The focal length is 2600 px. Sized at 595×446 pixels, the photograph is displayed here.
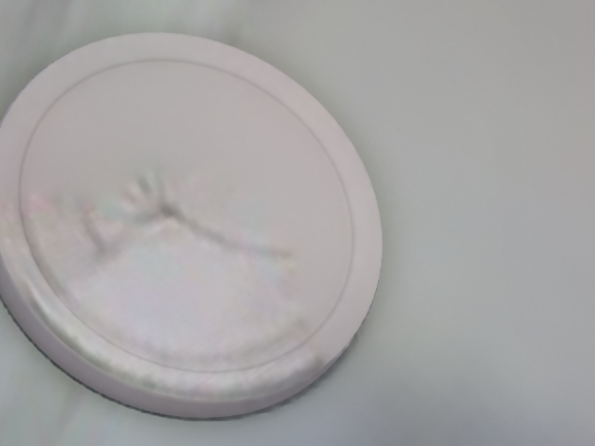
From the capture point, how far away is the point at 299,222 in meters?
0.50

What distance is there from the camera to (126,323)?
1.571 feet

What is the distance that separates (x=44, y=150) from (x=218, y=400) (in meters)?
0.06

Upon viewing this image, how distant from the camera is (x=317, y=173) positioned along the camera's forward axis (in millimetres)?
508

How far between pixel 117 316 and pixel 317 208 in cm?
4.9

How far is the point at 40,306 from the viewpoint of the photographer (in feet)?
1.55

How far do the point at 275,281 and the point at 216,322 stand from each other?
0.02 metres

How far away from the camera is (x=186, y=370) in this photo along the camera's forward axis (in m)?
0.48

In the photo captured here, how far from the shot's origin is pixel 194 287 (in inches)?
19.18

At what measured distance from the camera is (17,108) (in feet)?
1.61

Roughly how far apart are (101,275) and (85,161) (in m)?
0.02

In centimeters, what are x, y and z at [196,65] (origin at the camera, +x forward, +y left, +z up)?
(51.0, 2.0, 3.1)

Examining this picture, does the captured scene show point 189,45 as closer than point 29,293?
No

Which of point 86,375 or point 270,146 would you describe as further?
point 270,146

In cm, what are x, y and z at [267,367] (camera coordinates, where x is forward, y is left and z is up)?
(48.4, 0.6, -2.7)

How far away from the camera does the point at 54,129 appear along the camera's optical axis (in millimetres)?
492
